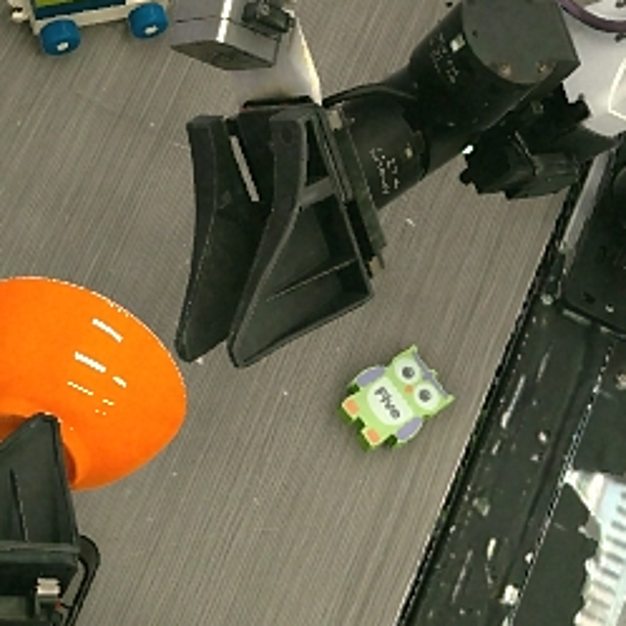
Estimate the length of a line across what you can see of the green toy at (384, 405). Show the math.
Real size ≈ 6.5 cm
Opposite edges: (357, 428), (430, 369)
Size in the image = √((430 − 357)² + (428 − 369)²) = 94 px
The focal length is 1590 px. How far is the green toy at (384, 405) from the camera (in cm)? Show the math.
Depth = focal length × real size / size in the image = 1590 × 6.5 / 94 = 109.9 cm
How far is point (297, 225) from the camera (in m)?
0.772
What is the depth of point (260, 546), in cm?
103.9
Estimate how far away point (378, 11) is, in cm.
116.8
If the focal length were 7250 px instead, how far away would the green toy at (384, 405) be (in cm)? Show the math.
Depth = focal length × real size / size in the image = 7250 × 6.5 / 94 = 501.3 cm
